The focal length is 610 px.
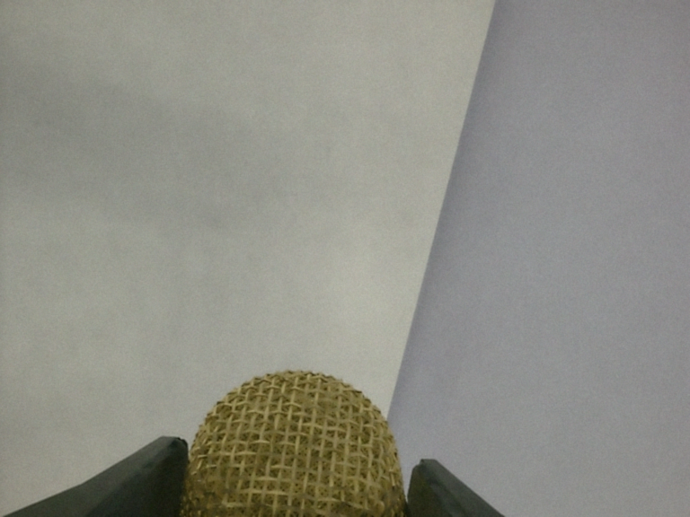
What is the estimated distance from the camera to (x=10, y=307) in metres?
0.288

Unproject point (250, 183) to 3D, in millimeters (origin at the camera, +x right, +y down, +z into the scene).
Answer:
(-54, -43, 346)

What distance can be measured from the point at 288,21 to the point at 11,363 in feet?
0.744

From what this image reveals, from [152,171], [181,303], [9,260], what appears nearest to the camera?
[9,260]

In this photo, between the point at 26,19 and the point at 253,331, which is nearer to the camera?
the point at 26,19

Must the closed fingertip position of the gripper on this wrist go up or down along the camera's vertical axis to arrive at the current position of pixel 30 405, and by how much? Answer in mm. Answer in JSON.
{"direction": "down", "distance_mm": 33}

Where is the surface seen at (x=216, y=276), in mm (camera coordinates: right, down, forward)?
(-73, 10, 349)

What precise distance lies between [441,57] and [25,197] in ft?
0.881

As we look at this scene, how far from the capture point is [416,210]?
0.430 metres

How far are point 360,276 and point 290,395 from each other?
0.297 meters

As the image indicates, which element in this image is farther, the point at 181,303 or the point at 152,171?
the point at 181,303

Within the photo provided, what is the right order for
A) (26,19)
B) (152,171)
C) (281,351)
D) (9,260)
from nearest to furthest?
(26,19), (9,260), (152,171), (281,351)

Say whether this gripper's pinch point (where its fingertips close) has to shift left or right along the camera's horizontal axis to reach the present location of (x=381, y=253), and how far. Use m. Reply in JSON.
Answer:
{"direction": "right", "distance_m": 0.035}

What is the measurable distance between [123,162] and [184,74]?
5.4 cm

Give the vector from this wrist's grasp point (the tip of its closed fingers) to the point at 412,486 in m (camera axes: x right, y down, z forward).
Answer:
(0.025, 0.009, -0.002)

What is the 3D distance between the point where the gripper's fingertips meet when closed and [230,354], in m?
0.241

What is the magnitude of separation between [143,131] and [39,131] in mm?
47

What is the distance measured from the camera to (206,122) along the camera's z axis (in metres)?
0.322

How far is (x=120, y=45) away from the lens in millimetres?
287

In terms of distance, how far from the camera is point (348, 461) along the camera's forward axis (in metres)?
0.109

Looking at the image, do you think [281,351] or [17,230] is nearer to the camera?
[17,230]

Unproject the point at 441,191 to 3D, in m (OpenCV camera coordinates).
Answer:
(0.070, -0.048, 0.440)

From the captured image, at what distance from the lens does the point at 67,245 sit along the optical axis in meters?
0.296

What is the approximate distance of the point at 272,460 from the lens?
10.8 cm

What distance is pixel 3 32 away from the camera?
258mm

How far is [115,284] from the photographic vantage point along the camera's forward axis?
31.5 centimetres

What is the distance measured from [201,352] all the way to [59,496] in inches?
10.56
